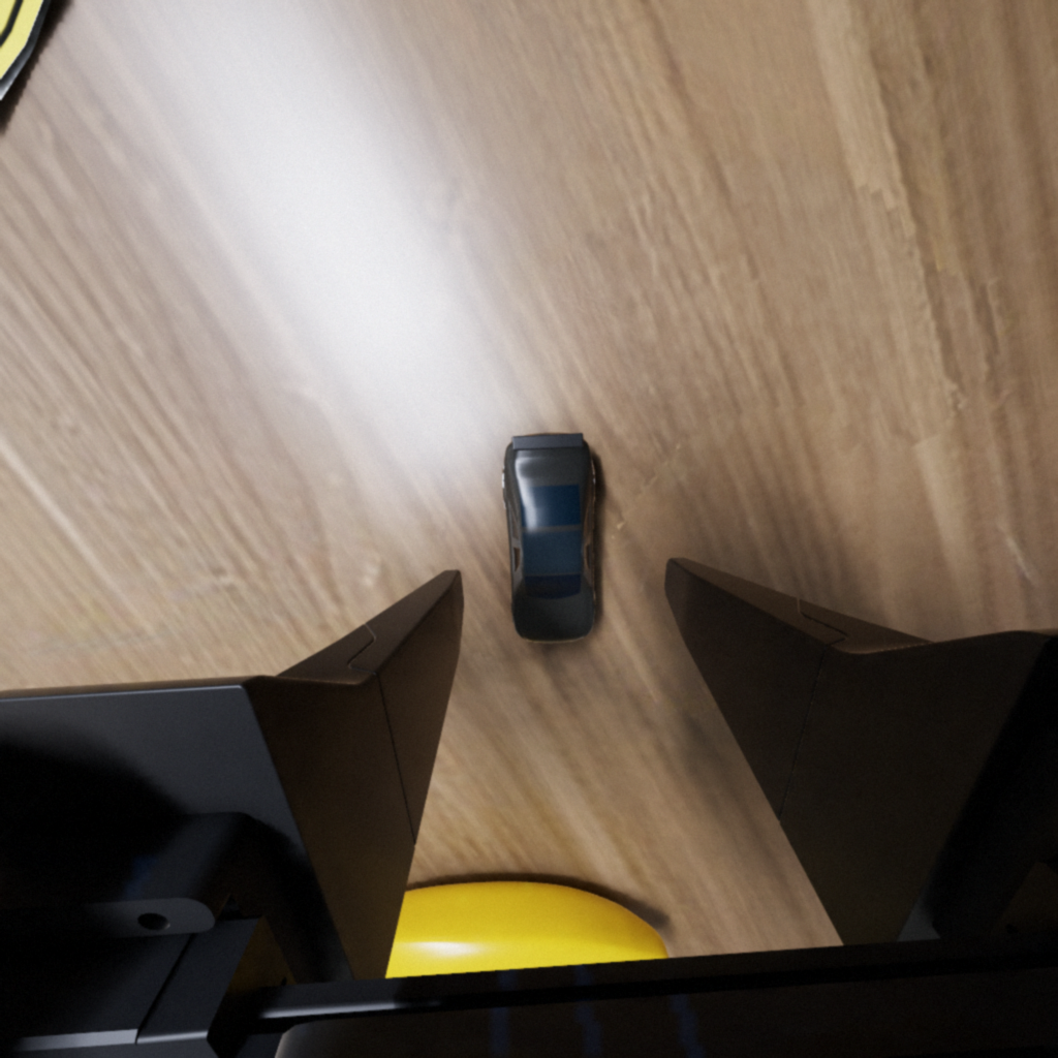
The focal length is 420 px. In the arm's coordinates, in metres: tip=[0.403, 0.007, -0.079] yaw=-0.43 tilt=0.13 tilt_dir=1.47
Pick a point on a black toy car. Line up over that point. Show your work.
Black toy car: pixel (554, 577)
Where the gripper would land: (560, 561)
Gap right in the image ≈ -0.002 m
Gap up in the image ≈ -0.006 m
Image right, in the arm's axes = (cos(yaw), sin(yaw)) = (cos(-0.43), sin(-0.43)) = (0.909, -0.417)
Image up, in the arm's axes = (-sin(yaw), cos(yaw)) = (0.417, 0.909)
Move = gap right × image right + gap up × image up = -0.002 × (0.909, -0.417) + (-0.006) × (0.417, 0.909) = (-0.004, -0.005) m
Goal = tip + move = (0.403, 0.007) + (-0.004, -0.005) = (0.399, 0.002) m
Length of the move = √((-0.004)² + (-0.005)²) = 0.006 m
Lined up already (within 0.02 m)? 0.006 < 0.02, so yes
